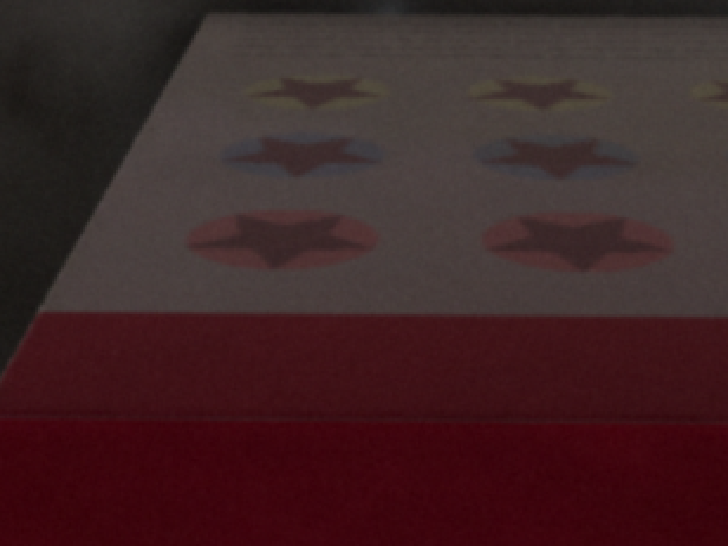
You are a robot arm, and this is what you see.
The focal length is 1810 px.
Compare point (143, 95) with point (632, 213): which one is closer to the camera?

point (632, 213)

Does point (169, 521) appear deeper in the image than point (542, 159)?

no

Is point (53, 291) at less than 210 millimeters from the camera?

yes

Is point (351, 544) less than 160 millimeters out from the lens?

yes

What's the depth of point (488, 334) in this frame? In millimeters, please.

107 millimeters

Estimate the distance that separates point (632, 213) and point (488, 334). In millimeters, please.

26 millimeters

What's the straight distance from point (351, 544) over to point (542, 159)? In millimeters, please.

53 millimeters

